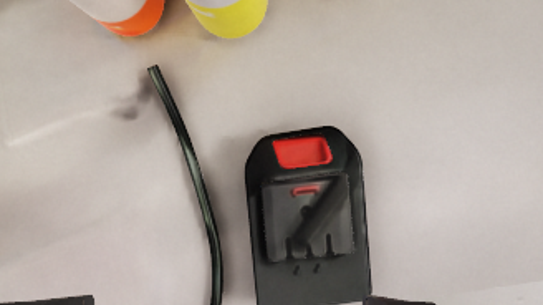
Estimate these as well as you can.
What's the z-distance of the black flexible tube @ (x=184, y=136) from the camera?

13.2 in

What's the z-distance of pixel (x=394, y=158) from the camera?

13.1 in

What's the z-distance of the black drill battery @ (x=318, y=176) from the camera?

11.6 in

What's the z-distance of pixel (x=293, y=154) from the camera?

11.8 in

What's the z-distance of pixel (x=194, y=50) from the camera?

13.6 in

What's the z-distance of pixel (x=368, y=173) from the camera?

13.1 in

